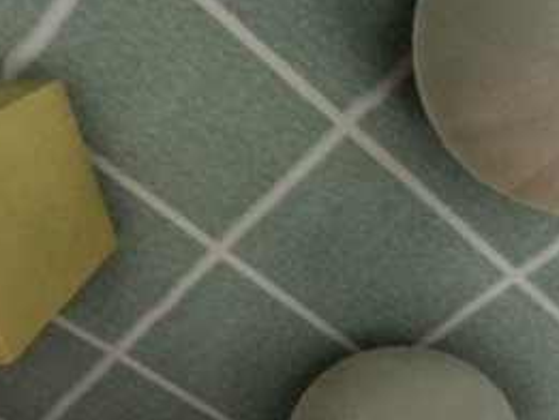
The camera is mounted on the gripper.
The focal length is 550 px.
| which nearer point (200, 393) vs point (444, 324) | point (444, 324) |
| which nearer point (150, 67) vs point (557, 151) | point (557, 151) |
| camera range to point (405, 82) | 9.3 centimetres |
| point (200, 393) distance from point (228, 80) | 7.7 centimetres |
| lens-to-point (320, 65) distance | 9.4 centimetres |
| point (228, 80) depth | 10.1 centimetres |
